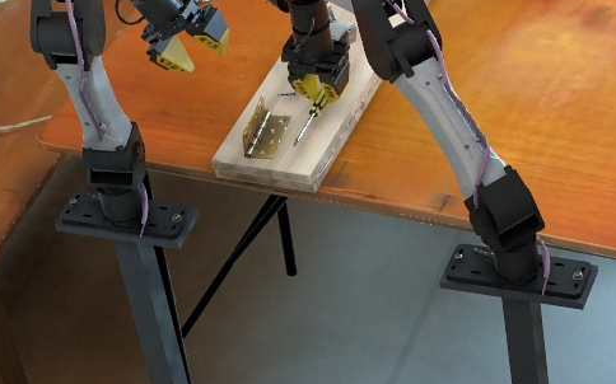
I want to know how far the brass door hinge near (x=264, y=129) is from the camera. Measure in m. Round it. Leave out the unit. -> 3.4
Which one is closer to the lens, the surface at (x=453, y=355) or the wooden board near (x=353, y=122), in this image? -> wooden board near (x=353, y=122)
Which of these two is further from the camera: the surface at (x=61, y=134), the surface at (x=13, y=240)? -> surface at (x=13, y=240)
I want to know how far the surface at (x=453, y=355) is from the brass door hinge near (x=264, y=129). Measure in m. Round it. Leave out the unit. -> 0.9
